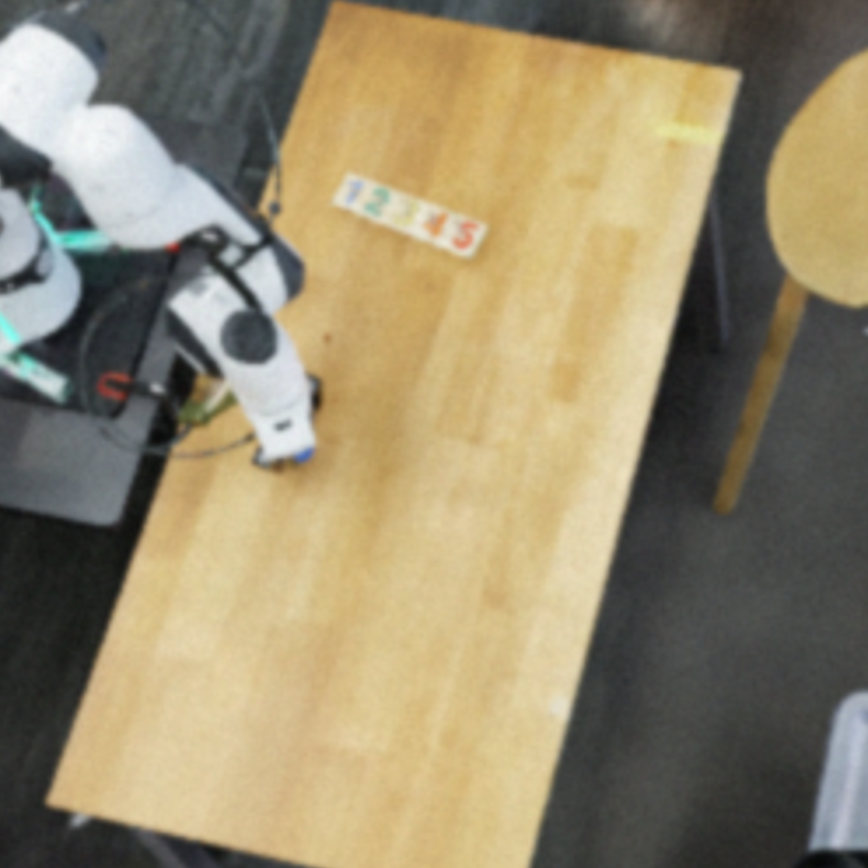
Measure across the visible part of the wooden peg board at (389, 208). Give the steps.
Physical size ~ 21.8 cm
Edge pixels: (339, 189), (482, 244)
Size in the image = sqrt((482 - 339)**2 + (244 - 189)**2) = 153 px
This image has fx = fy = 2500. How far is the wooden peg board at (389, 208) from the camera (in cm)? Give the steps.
Distance = focal length * physical size / size in the image = 2500 * 21.8 / 153 = 356.2 cm
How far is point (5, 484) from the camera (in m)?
3.240
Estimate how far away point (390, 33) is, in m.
3.533
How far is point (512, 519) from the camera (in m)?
3.179
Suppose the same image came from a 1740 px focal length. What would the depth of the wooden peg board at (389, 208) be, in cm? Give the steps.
Distance = focal length * physical size / size in the image = 1740 * 21.8 / 153 = 247.9 cm
